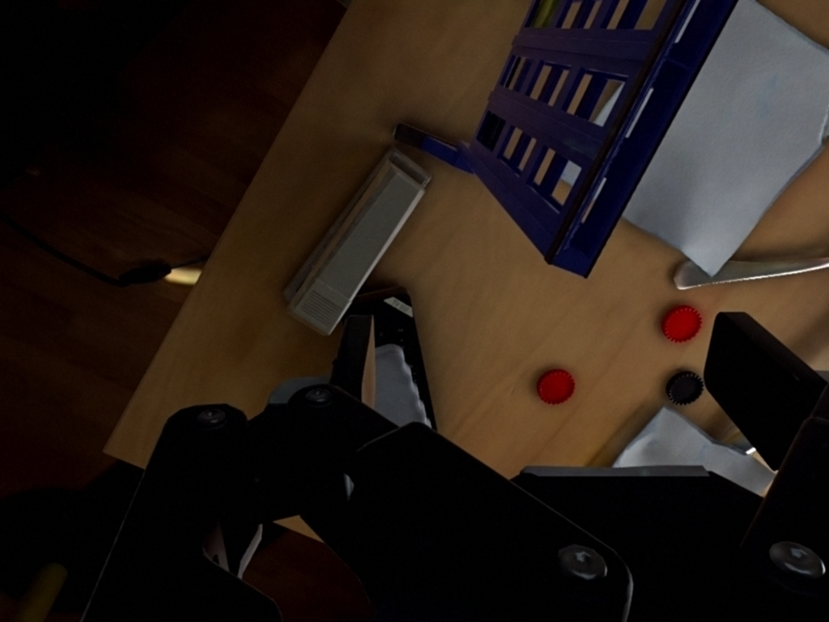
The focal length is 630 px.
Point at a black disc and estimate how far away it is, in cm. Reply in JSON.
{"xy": [684, 394], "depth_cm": 55.6}
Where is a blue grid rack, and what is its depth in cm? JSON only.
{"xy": [609, 142], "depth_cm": 21.4}
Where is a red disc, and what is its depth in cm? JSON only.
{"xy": [548, 385], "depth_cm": 53.9}
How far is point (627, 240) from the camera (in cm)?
49.6
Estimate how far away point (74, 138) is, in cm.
112.3
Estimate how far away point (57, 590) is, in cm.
138.4
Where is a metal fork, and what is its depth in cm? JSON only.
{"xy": [696, 277], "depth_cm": 51.2}
